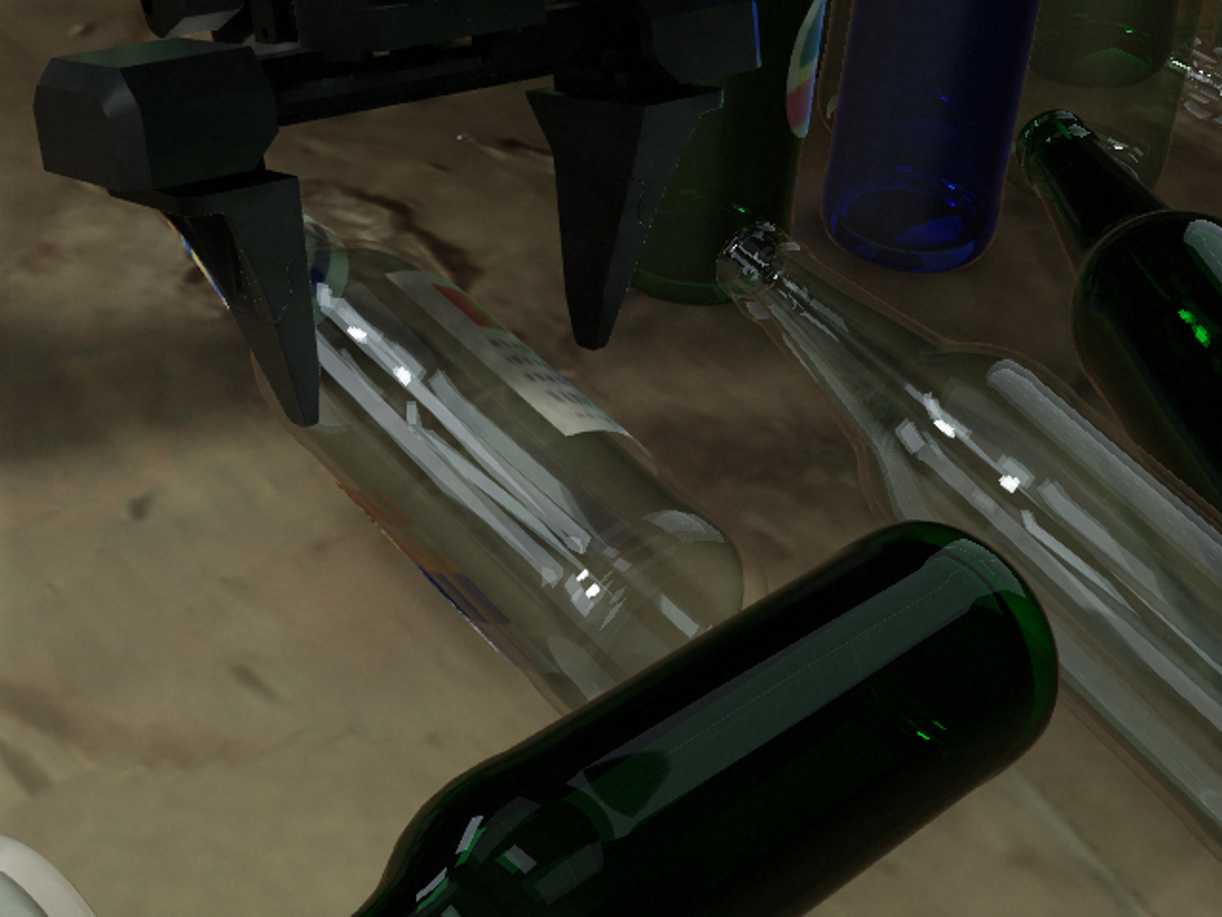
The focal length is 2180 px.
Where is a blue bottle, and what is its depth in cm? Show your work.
Position in the image: (911, 90)
Edge pixels: (834, 114), (1013, 142)
Apparent size = sqrt((1013 - 834)**2 + (142 - 114)**2) = 181 px
Physical size ~ 6.1 cm
Depth = focal length * physical size / apparent size = 2180 * 6.1 / 181 = 73.5 cm
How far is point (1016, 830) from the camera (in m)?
0.531
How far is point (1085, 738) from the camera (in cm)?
56.1
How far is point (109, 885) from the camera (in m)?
0.494
